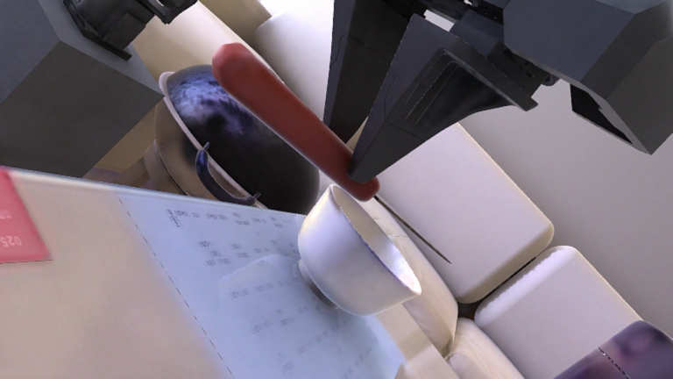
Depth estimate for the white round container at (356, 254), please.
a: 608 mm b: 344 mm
b
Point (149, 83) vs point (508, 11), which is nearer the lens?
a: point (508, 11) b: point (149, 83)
a
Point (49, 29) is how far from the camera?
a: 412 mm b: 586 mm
a
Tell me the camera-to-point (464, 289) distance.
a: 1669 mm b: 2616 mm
a
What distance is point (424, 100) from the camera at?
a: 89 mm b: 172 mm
b
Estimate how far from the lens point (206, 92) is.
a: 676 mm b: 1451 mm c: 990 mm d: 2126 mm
a
